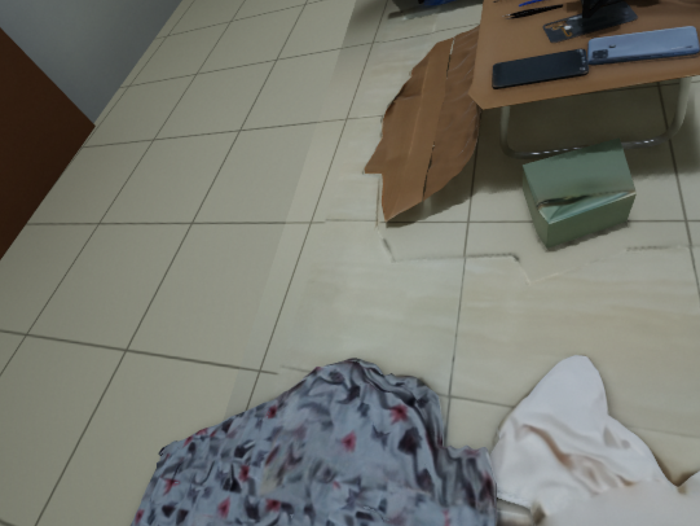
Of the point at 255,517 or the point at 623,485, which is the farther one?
the point at 255,517

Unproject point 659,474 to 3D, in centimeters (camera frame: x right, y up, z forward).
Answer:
(43.0, -29.4, 63.1)

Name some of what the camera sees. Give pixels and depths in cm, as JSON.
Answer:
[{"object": "grey blue smartphone", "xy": [667, 39], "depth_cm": 76.0}, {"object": "black phone", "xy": [520, 77], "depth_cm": 82.7}, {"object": "dark grey phone back cover", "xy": [623, 9], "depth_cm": 84.8}, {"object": "green container", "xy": [598, 175], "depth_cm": 85.0}]

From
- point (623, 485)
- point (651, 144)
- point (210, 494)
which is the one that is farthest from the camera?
point (651, 144)

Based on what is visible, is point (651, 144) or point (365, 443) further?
point (651, 144)

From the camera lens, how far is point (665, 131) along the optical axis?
3.062ft

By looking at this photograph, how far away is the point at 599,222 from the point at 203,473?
2.950 feet

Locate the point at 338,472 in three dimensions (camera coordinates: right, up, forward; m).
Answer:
(-0.020, -0.341, 0.731)

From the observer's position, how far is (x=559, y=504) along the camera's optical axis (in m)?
0.66

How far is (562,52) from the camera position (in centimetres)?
82.8

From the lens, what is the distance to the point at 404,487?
0.70 metres

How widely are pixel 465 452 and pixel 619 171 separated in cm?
59.3

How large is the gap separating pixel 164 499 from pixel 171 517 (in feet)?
0.15

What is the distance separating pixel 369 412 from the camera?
2.559ft

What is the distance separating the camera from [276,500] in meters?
0.74

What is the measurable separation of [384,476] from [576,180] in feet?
2.13

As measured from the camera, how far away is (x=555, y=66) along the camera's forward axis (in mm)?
812

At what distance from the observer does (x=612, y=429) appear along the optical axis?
2.272ft
